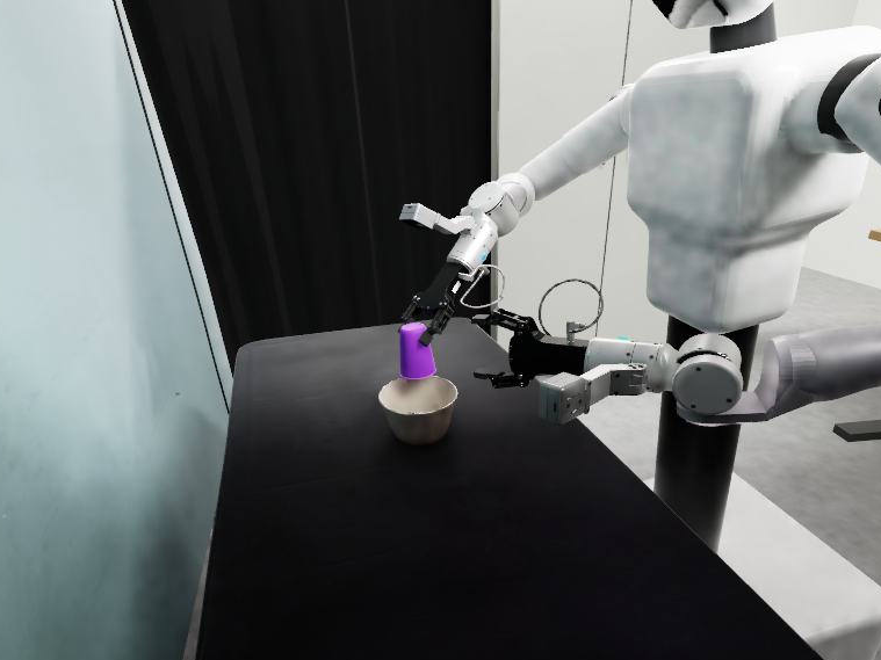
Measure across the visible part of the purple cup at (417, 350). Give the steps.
Actual size: about 9.6 cm
Edges: (417, 322), (417, 379)
Apparent size = 379 - 322 = 57 px
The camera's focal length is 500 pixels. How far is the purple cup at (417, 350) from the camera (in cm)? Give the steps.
Depth = focal length * actual size / apparent size = 500 * 9.6 / 57 = 84.2 cm
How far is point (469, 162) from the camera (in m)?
2.079
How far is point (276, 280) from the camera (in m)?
2.184
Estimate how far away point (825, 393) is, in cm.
47.8
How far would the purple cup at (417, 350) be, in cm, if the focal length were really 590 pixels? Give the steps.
Depth = focal length * actual size / apparent size = 590 * 9.6 / 57 = 99.4 cm
